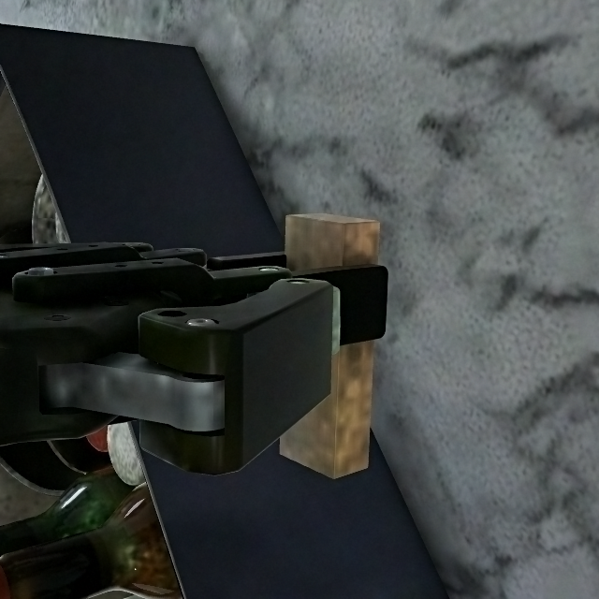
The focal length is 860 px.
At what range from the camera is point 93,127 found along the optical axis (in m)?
0.388

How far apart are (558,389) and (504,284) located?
1.73 inches

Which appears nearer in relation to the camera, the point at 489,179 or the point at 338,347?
the point at 338,347

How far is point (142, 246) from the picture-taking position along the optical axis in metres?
0.250

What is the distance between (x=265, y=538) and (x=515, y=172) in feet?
0.545

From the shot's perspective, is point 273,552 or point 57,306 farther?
point 273,552

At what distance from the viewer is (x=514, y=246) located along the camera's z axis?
32.4 centimetres

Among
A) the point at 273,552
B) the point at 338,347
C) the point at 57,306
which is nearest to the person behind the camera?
the point at 57,306

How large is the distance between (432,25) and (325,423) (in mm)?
177

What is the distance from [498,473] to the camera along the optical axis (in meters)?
0.338

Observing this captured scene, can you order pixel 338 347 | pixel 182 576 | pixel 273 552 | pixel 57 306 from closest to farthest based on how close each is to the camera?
1. pixel 57 306
2. pixel 338 347
3. pixel 182 576
4. pixel 273 552

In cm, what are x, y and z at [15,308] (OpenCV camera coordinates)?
(-5.7, 0.2, 17.4)

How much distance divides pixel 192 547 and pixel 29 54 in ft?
0.763

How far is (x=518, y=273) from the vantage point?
32.3cm

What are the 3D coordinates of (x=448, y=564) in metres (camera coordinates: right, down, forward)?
(0.062, 0.111, 0.361)

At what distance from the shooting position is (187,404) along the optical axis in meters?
0.152

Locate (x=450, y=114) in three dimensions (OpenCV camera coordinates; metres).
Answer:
(0.060, -0.073, 0.341)

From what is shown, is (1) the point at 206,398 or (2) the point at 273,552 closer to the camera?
(1) the point at 206,398

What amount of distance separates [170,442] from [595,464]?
198 mm

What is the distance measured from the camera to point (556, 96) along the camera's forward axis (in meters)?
0.305

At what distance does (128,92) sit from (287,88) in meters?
0.077

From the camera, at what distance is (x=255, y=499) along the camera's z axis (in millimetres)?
334

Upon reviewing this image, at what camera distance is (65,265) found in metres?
0.209
